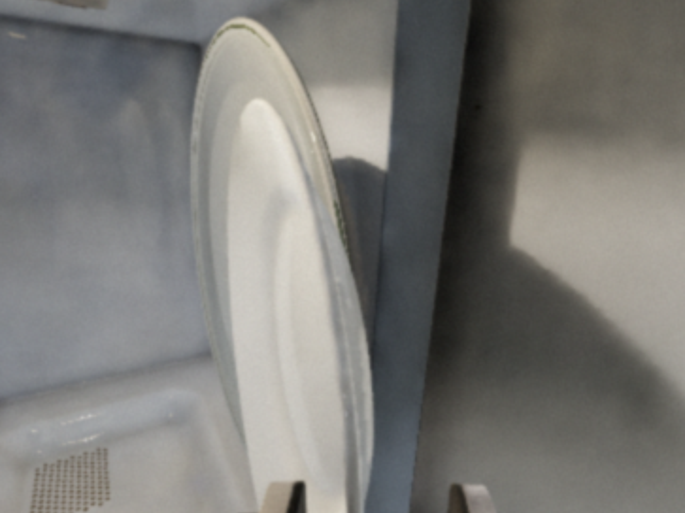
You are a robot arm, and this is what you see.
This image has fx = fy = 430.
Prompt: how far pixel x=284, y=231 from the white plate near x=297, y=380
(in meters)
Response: 0.066 m

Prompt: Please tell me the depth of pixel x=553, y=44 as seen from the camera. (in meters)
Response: 0.126 m

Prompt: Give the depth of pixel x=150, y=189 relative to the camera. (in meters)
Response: 0.363 m

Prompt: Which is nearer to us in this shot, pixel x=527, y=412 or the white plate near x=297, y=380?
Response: pixel x=527, y=412

